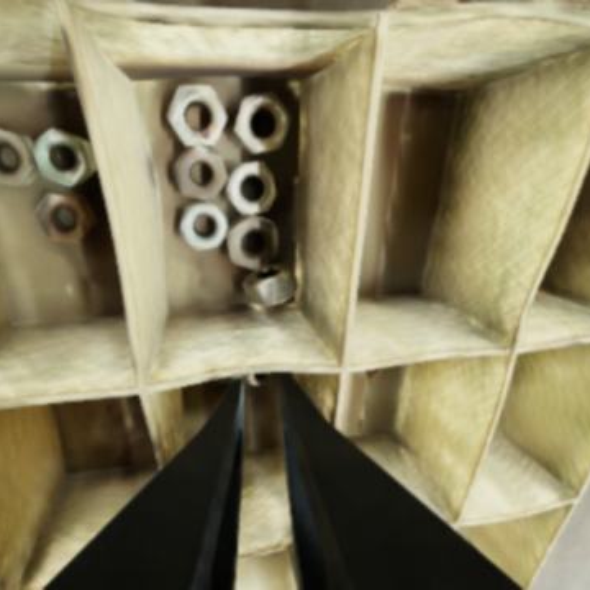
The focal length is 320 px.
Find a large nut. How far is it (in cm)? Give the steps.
Location: (274, 107)
Edges: (233, 130), (289, 115)
Apparent size = √((289 − 233)² + (130 − 115)²) = 58 px
Real size ≈ 1.4 cm
Depth = focal length × real size ÷ apparent size = 320 × 1.4 ÷ 58 = 7.7 cm
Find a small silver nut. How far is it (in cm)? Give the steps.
Location: (264, 194)
Edges: (224, 188), (278, 188)
Apparent size = 278 − 224 = 54 px
Real size ≈ 1.4 cm
Depth = focal length × real size ÷ apparent size = 320 × 1.4 ÷ 54 = 8.3 cm
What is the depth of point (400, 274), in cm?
10.5
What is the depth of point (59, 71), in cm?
6.2
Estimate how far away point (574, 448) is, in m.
0.105
